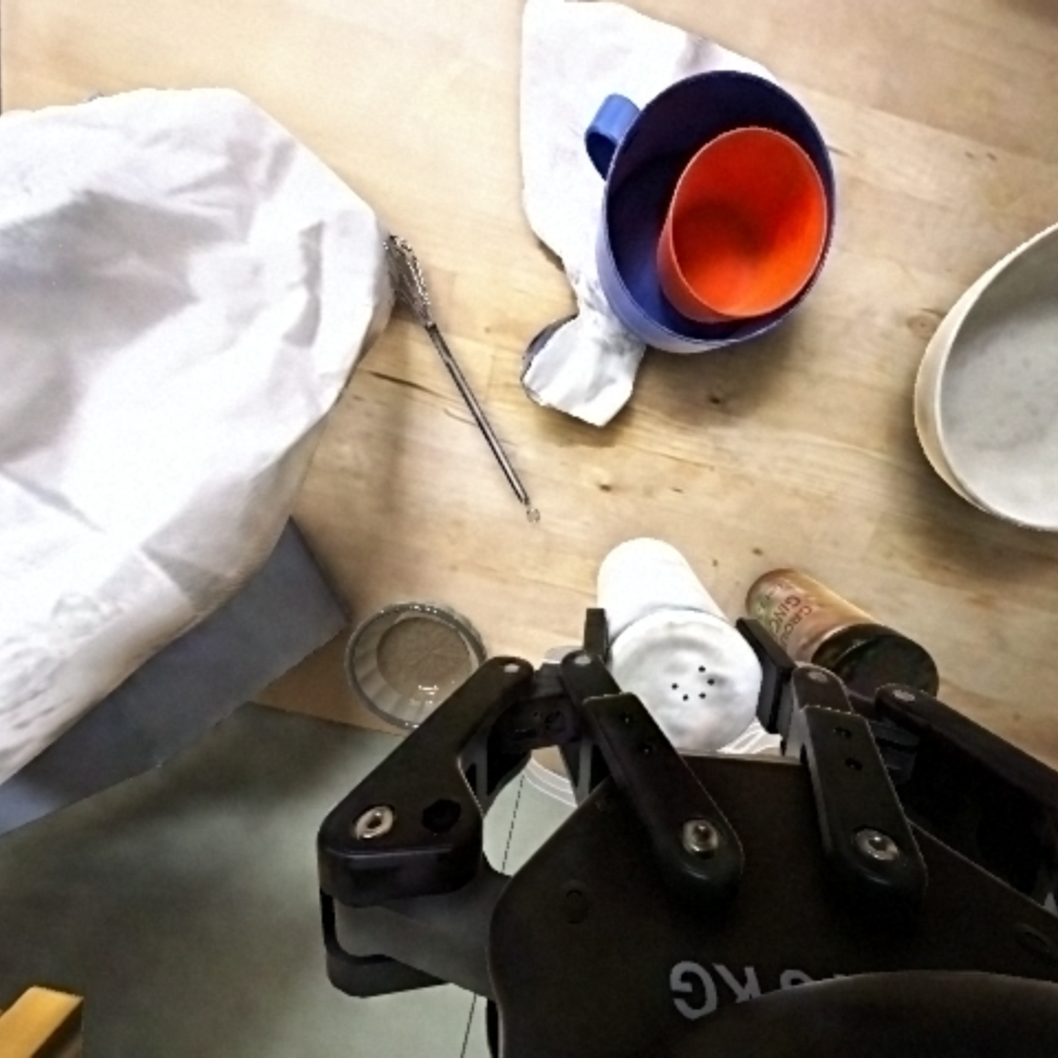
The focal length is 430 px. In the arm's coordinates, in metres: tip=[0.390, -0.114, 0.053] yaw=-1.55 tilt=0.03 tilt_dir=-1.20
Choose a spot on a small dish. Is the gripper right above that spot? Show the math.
Small dish: at (408, 673)
Where the gripper would land: (643, 574)
Error right in the image ≈ -0.145 m
Error up in the image ≈ -0.090 m
Image right, in the arm's axes = (cos(yaw), sin(yaw)) = (cos(-1.55), sin(-1.55)) = (0.021, -1.000)
Image up, in the arm's axes = (-sin(yaw), cos(yaw)) = (1.000, 0.021)
Move = error right × image right + error up × image up = -0.145 × (0.021, -1.000) + (-0.090) × (1.000, 0.021) = (-0.093, 0.143) m
Target = tip + move = (0.390, -0.114) + (-0.093, 0.143) = (0.297, 0.029) m
Distance to move = √((-0.093)² + 0.143²) = 0.171 m
Lined up (within 0.02 m)? 0.171 ≥ 0.02, so no
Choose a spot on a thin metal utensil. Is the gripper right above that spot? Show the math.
Thin metal utensil: at (516, 488)
Where the gripper would land: (643, 574)
Error right in the image ≈ -0.076 m
Error up in the image ≈ 0.039 m
Image right, in the arm's axes = (cos(yaw), sin(yaw)) = (cos(-1.55), sin(-1.55)) = (0.021, -1.000)
Image up, in the arm's axes = (-sin(yaw), cos(yaw)) = (1.000, 0.021)
Move = error right × image right + error up × image up = -0.076 × (0.021, -1.000) + 0.039 × (1.000, 0.021) = (0.037, 0.077) m
Target = tip + move = (0.390, -0.114) + (0.037, 0.077) = (0.427, -0.037) m
Distance to move = √(0.037² + 0.077²) = 0.085 m
Lined up (within 0.02 m)? 0.085 ≥ 0.02, so no
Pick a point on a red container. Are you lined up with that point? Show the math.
Red container: at (776, 214)
Where the gripper would land: (643, 574)
Error right in the image ≈ 0.052 m
Error up in the image ≈ 0.185 m
Image right, in the arm's axes = (cos(yaw), sin(yaw)) = (cos(-1.55), sin(-1.55)) = (0.021, -1.000)
Image up, in the arm's axes = (-sin(yaw), cos(yaw)) = (1.000, 0.021)
Move = error right × image right + error up × image up = 0.052 × (0.021, -1.000) + 0.185 × (1.000, 0.021) = (0.186, -0.048) m
Target = tip + move = (0.390, -0.114) + (0.186, -0.048) = (0.576, -0.162) m
Distance to move = √(0.186² + (-0.048)²) = 0.192 m
Lined up (within 0.02 m)? 0.192 ≥ 0.02, so no
